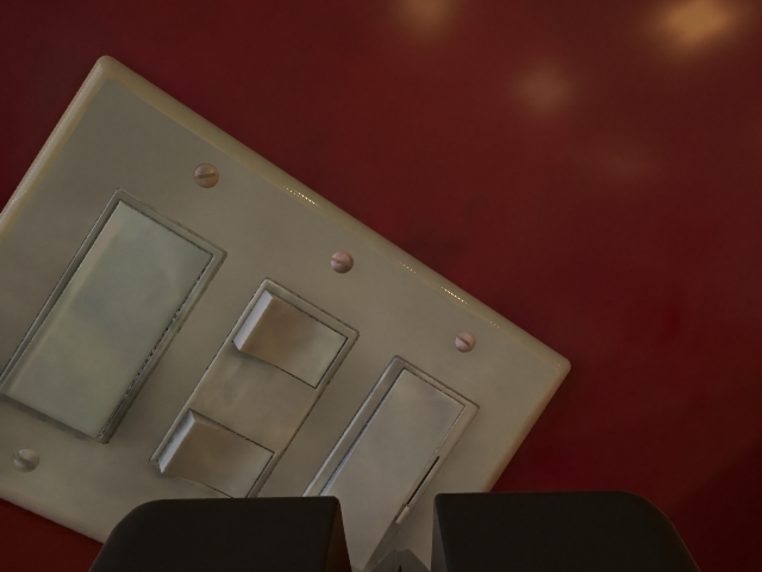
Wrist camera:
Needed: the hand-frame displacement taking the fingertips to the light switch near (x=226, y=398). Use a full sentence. Reaching the light switch near (x=226, y=398) means the fingers travel 2.0in to the left, 1.4in up and 1.1in forward.
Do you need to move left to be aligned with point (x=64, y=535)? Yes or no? yes
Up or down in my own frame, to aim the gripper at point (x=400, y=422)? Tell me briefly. The gripper should go up.
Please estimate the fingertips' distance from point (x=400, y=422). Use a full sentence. The gap from the gripper tips to point (x=400, y=422) is around 1.5in.
